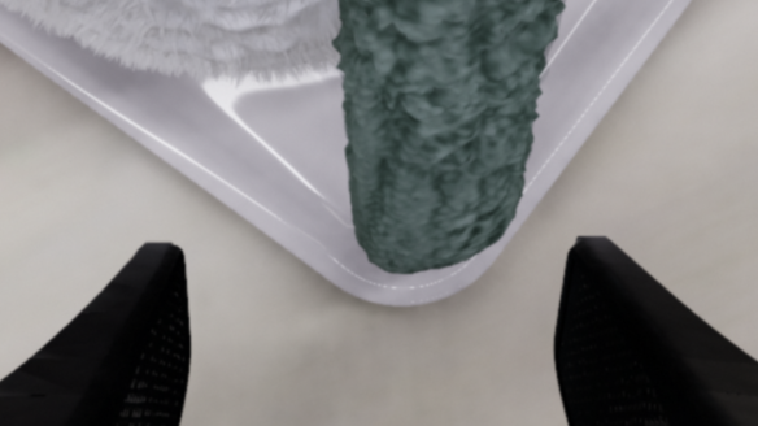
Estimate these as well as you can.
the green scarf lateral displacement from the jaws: Right by 0.8 cm.
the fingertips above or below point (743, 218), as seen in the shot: Below.
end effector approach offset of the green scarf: 0.9 cm.
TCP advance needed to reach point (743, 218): 11.0 cm.
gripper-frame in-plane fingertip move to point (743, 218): Right by 11.2 cm; down by 5.4 cm.
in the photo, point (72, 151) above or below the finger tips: Above.
